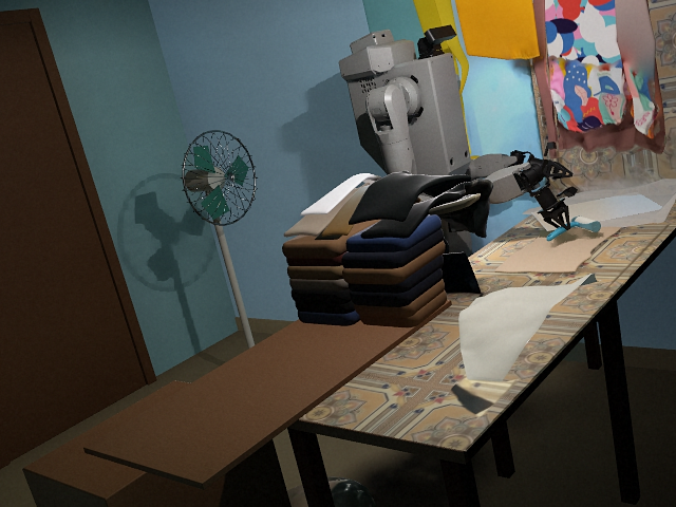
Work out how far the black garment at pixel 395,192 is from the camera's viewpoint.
6.4ft.
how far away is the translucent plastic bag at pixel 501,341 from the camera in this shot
5.5ft.
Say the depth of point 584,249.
7.4ft.
